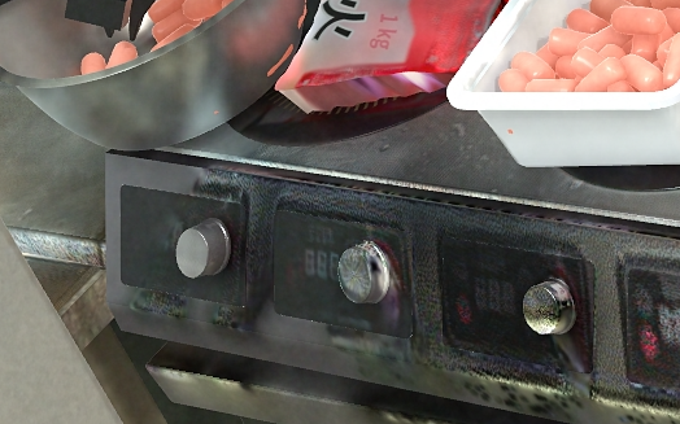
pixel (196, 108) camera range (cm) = 263
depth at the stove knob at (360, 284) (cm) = 252
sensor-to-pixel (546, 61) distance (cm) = 245
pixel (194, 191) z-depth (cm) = 266
